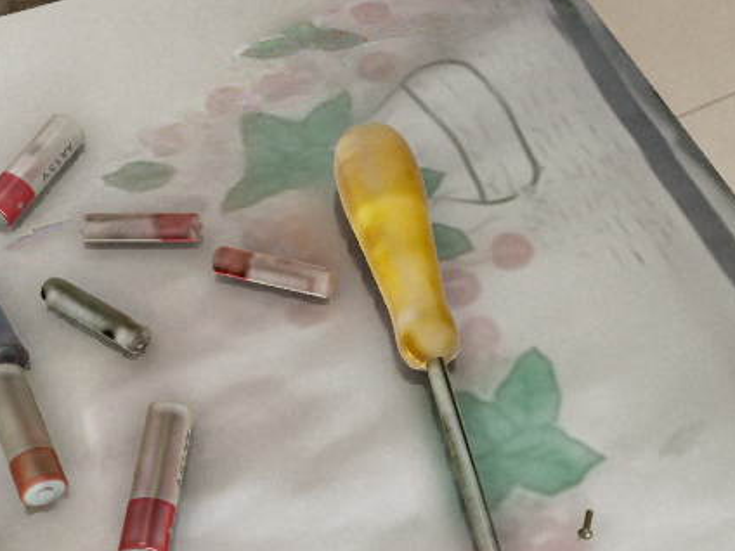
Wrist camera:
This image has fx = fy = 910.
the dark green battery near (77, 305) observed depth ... 32 cm
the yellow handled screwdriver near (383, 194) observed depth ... 31 cm
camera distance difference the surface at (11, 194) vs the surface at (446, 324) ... 7 cm
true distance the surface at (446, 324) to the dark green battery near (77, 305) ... 13 cm
